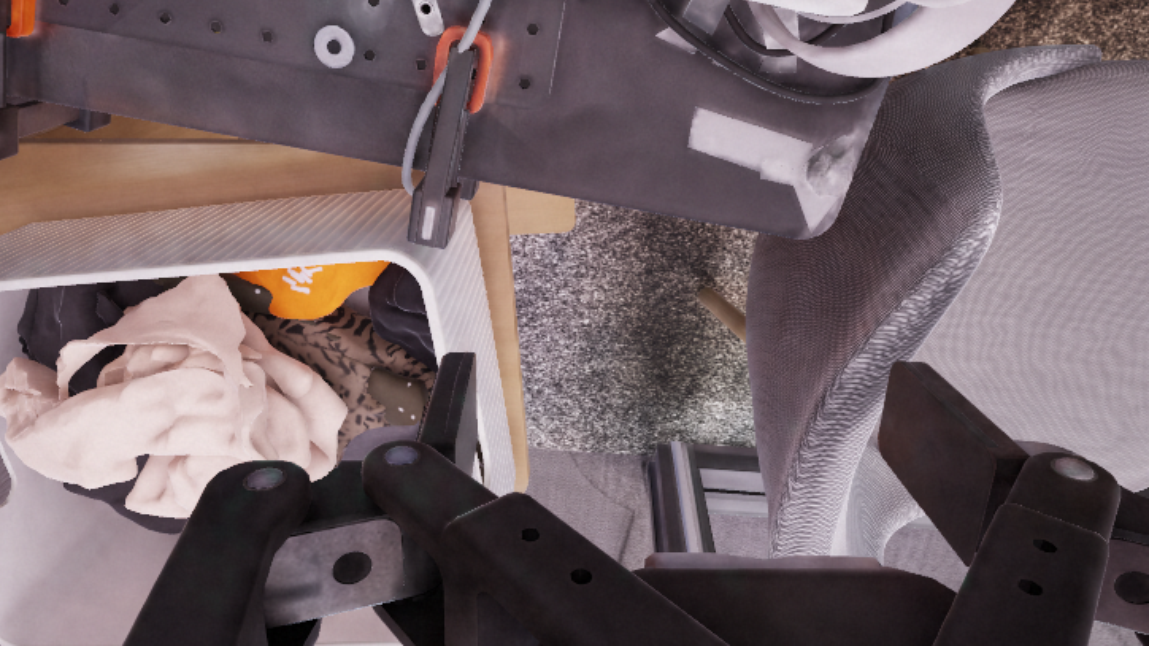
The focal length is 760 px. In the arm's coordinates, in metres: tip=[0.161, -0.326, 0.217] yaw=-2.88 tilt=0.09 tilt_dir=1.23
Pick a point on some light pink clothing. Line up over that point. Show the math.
Light pink clothing: pixel (178, 359)
Where the gripper would land: (629, 136)
Error right in the picture ~ -0.276 m
Error up in the picture ~ -0.163 m
Picture right, in the arm's axes = (cos(yaw), sin(yaw)) = (cos(-2.88), sin(-2.88)) = (-0.966, -0.259)
Picture up, in the arm's axes = (-sin(yaw), cos(yaw)) = (0.259, -0.966)
Move = error right * picture right + error up * picture up = -0.276 * (-0.966, -0.259) + (-0.163) * (0.259, -0.966) = (0.224, 0.229) m
New position = tip + move = (0.161, -0.326) + (0.224, 0.229) = (0.385, -0.097) m
Length of the move = sqrt(0.224**2 + 0.229**2) = 0.320 m
Lined up before moving (within 0.02 m)? 0.320 >= 0.02, so no
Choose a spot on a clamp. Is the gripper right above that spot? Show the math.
Clamp: pixel (446, 129)
Where the gripper would land: (629, 136)
Error right in the picture ~ -0.086 m
Error up in the picture ~ 0.008 m
Picture right, in the arm's axes = (cos(yaw), sin(yaw)) = (cos(-2.88), sin(-2.88)) = (-0.966, -0.259)
Picture up, in the arm's axes = (-sin(yaw), cos(yaw)) = (0.259, -0.966)
Move = error right * picture right + error up * picture up = -0.086 * (-0.966, -0.259) + 0.008 * (0.259, -0.966) = (0.085, 0.015) m
New position = tip + move = (0.161, -0.326) + (0.085, 0.015) = (0.246, -0.311) m
Length of the move = sqrt(0.085**2 + 0.015**2) = 0.086 m
Lined up (within 0.02 m)? 0.086 >= 0.02, so no
